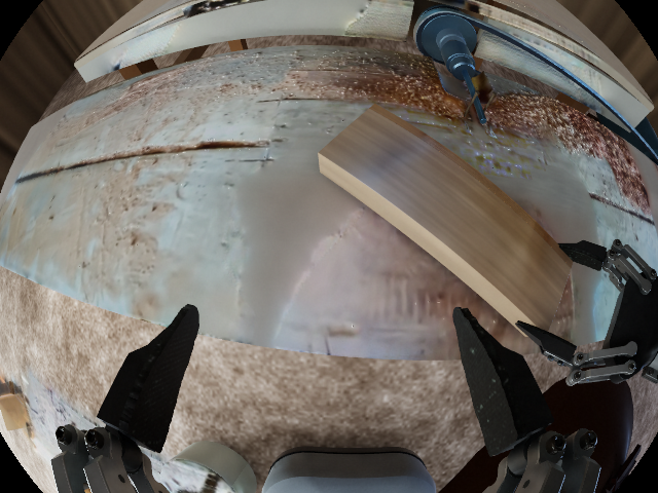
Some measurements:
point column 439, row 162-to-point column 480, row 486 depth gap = 44.3cm
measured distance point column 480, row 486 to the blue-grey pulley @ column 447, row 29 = 148.4cm
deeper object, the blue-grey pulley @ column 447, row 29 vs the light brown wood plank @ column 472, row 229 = the blue-grey pulley
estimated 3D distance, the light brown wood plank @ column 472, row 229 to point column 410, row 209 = 5.1cm
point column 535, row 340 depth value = 15.4cm
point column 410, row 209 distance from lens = 18.2cm
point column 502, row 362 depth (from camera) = 6.2cm
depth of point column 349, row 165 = 19.4cm
